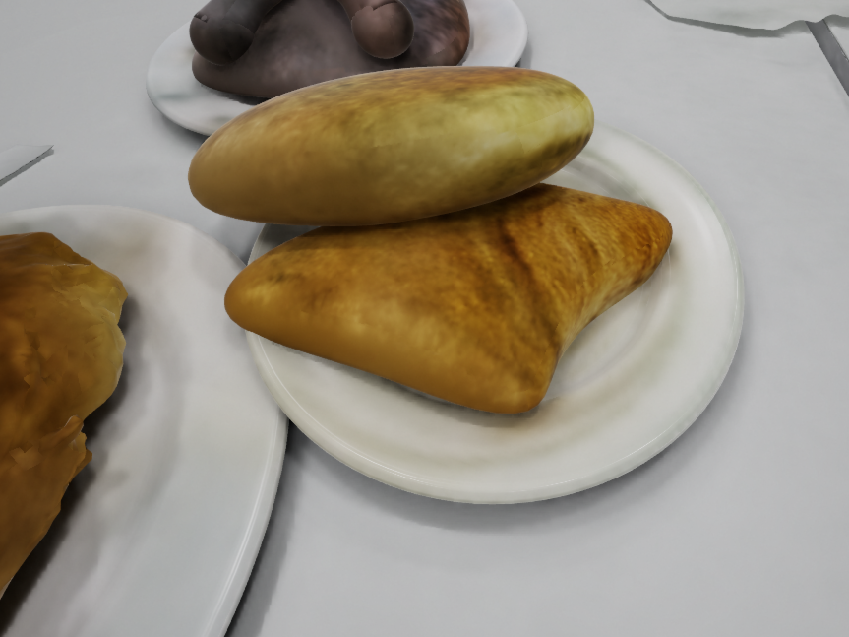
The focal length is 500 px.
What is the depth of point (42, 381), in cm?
10.7
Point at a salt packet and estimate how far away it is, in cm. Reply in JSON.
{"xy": [25, 154], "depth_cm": 20.9}
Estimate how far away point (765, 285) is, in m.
0.148
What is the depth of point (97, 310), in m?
0.124
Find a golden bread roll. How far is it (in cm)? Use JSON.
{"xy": [405, 157], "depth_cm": 11.1}
